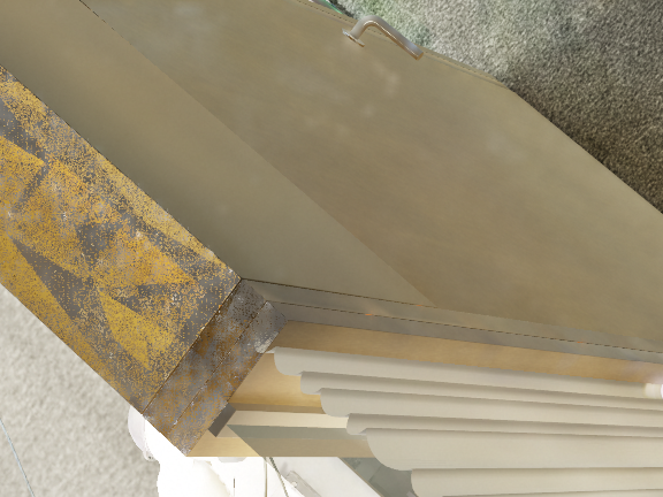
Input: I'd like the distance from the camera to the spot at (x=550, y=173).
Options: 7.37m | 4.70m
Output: 4.70m
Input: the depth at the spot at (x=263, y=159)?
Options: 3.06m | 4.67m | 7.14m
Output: 3.06m
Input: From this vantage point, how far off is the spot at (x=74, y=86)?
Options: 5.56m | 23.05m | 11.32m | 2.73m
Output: 2.73m
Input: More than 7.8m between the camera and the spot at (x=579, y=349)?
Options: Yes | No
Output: No
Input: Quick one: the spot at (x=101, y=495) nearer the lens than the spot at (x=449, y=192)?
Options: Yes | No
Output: No
